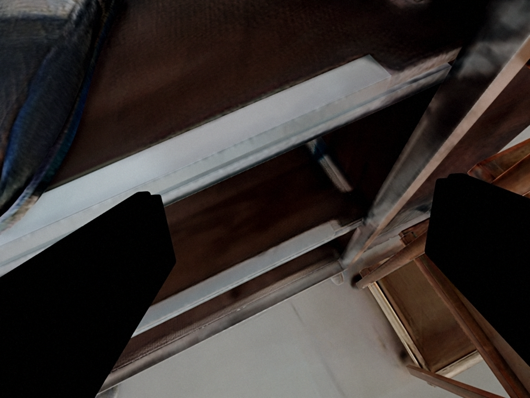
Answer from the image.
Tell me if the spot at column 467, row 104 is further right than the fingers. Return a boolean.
True
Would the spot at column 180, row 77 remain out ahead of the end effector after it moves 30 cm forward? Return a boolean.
False
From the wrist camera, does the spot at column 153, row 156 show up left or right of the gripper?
Left.
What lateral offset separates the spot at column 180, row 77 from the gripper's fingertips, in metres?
Left 0.074 m.
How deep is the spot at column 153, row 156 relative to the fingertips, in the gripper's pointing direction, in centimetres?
8.8 cm.
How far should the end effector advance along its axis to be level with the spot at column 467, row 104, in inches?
5.4 in.
